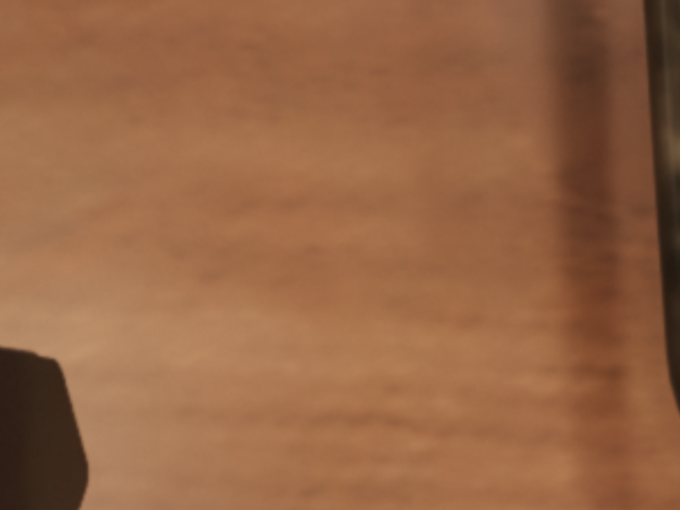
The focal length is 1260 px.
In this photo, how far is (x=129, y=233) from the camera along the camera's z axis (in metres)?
0.189

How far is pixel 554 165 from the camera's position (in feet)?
0.602

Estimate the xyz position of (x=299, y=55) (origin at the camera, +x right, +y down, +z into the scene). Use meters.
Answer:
(-0.006, -0.029, 0.187)

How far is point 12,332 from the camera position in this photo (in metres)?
0.191

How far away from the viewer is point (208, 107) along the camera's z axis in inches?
7.42

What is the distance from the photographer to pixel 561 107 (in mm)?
184

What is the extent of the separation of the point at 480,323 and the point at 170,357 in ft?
0.150

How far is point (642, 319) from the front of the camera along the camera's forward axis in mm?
182

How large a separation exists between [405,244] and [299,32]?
0.113 feet

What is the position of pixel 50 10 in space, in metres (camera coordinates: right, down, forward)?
(-0.041, -0.035, 0.191)

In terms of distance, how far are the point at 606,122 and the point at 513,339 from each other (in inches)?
1.37

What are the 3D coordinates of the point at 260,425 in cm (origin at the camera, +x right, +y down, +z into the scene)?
(-1.2, 2.5, 18.8)

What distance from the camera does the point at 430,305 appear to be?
185 mm

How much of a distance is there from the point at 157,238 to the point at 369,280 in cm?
3.2

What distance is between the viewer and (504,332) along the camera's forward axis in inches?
7.25

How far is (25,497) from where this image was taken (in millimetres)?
83

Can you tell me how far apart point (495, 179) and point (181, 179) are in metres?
0.046
